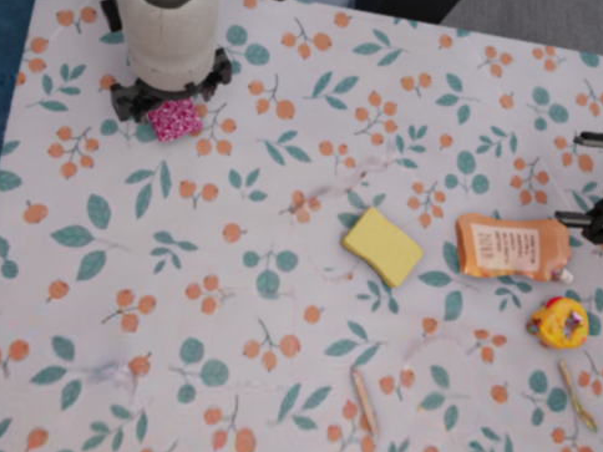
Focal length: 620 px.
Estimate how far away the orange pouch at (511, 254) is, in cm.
95.3
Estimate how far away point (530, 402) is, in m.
0.882
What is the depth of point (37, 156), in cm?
78.3
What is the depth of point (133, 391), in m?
0.754
